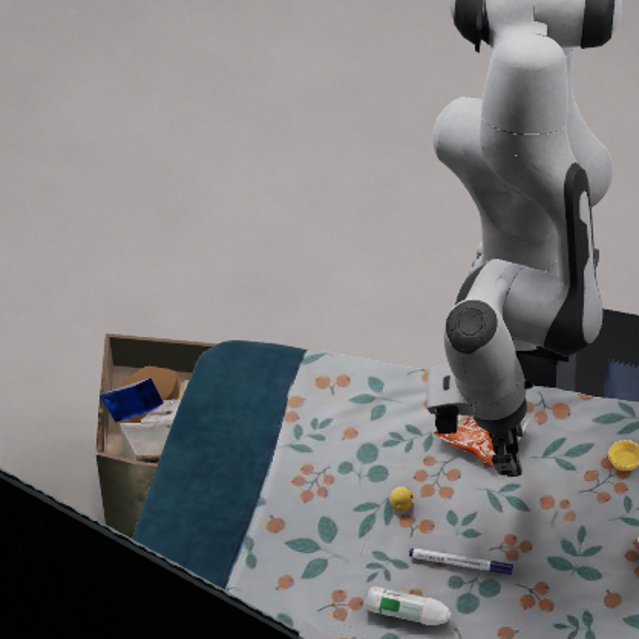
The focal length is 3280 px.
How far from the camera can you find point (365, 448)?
4594 millimetres

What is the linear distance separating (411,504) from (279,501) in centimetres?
18.3

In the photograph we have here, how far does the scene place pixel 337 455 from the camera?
180.65 inches

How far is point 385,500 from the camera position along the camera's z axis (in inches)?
178.57

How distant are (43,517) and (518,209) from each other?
1125mm

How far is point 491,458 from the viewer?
455.0 centimetres

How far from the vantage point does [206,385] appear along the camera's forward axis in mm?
4685

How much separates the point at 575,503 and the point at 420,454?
0.756 ft

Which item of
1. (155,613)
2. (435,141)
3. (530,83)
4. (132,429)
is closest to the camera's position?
(155,613)

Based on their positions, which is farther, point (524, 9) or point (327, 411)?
point (327, 411)

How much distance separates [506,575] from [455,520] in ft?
0.380

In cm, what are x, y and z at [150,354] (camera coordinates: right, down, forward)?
(-27.2, 5.7, 530.8)

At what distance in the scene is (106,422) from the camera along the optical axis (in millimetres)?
5241

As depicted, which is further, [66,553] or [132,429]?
[132,429]

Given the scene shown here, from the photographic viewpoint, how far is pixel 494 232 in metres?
4.540

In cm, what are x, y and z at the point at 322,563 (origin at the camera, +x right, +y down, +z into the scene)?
(0.4, 33.1, 446.9)

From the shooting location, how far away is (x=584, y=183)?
13.748 feet
